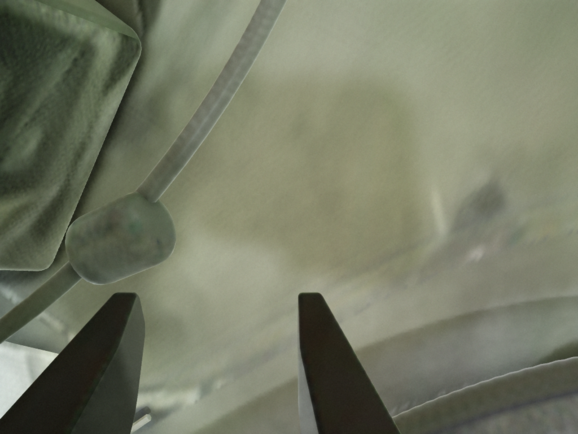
Query: Need the left-right offset of the grey cable at (95, 247) wrt the fingertips.
Result: Taken left-right from the claw, the grey cable at (95, 247) is located 1.4 inches left.
Query: Need the left-right offset of the point at (161, 165) wrt the fingertips.
Result: Taken left-right from the claw, the point at (161, 165) is located 0.8 inches left.
Query: Need the left-right offset of the point at (139, 215) wrt the fingertips.
Result: Taken left-right from the claw, the point at (139, 215) is located 1.0 inches left.
Query: Need the left-right offset of the point at (42, 116) wrt the fingertips.
Result: Taken left-right from the claw, the point at (42, 116) is located 3.0 inches left.
Query: how far till the fingertips are even with the grey cable at (95, 247)
Result: Along where the gripper points, the separation between its tips and the grey cable at (95, 247) is 1.5 inches.
Query: The point at (161, 165) — depth?
Result: From where the picture was taken, the point at (161, 165) is about 6.3 inches away.
